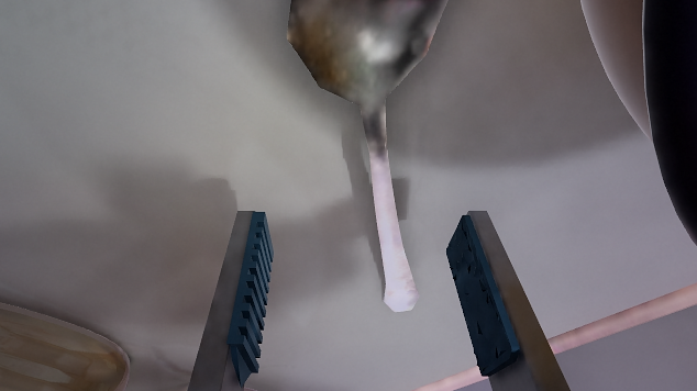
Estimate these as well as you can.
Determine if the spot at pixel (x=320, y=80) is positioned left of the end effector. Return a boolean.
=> true
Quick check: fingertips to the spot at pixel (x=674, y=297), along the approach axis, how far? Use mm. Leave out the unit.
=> 14
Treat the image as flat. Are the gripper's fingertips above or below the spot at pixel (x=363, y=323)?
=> above
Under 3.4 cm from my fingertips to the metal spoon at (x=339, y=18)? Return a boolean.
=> false
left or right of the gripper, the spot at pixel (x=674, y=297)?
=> right
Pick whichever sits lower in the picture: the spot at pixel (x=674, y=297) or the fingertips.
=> the spot at pixel (x=674, y=297)
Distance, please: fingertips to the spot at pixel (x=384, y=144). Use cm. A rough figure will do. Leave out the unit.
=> 3
